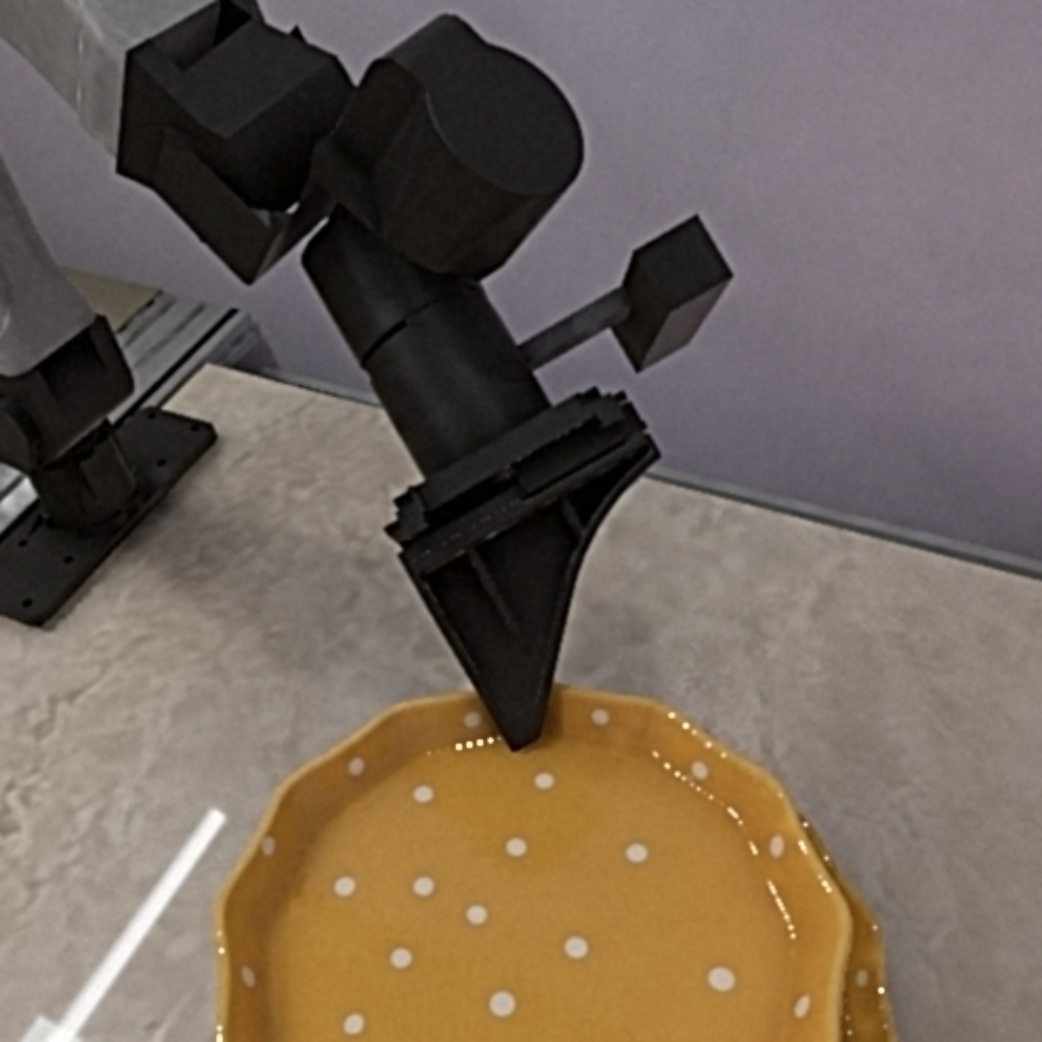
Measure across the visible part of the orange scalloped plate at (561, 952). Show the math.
Real size ≈ 18.7 cm
Edge pixels: (219, 974), (844, 974)
Size in pixels = 844 − 219 = 625 px
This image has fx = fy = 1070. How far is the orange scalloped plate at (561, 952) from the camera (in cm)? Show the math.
Depth = focal length × real size ÷ size in pixels = 1070 × 18.7 ÷ 625 = 32.0 cm
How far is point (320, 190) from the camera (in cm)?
38.5
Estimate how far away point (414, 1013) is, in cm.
32.8
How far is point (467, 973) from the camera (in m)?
0.34
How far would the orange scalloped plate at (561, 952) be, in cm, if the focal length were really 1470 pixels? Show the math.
Depth = focal length × real size ÷ size in pixels = 1470 × 18.7 ÷ 625 = 44.0 cm
